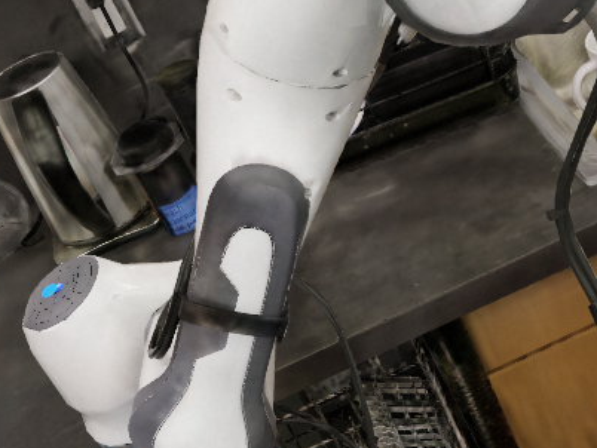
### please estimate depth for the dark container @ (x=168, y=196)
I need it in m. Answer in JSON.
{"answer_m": 1.68}

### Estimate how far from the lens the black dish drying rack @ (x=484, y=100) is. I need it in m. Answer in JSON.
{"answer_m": 1.62}

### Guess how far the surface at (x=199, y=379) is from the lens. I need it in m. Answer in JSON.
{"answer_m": 0.86}

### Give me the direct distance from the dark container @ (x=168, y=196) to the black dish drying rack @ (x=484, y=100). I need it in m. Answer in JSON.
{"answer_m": 0.41}

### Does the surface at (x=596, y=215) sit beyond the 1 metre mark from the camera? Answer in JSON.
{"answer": true}

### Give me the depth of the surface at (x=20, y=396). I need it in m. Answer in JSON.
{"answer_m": 1.57}

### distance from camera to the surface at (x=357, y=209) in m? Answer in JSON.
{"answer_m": 1.60}

